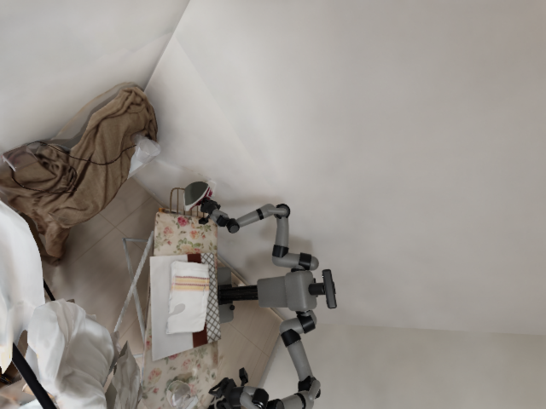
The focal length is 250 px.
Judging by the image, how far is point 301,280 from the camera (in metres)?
1.289

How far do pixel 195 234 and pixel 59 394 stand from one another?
0.962m

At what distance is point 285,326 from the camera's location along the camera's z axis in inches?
49.78

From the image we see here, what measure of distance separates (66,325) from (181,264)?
70.5 cm

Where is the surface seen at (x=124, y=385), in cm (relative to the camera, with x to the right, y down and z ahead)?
(-42.0, 51.2, 71.7)

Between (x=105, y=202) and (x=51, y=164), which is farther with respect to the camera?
(x=105, y=202)

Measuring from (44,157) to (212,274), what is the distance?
3.057 ft

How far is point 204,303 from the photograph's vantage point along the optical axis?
4.396ft

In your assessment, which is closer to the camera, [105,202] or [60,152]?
[60,152]

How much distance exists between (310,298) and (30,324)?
1.060 metres

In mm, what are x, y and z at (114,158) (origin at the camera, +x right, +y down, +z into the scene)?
(-785, -226, 1259)

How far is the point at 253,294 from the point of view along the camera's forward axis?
1794mm

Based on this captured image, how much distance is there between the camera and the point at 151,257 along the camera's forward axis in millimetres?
1256

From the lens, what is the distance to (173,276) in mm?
1276

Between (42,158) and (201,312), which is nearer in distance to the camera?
(42,158)

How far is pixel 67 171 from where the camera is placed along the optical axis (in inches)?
44.38

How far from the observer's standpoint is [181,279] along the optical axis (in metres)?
1.292
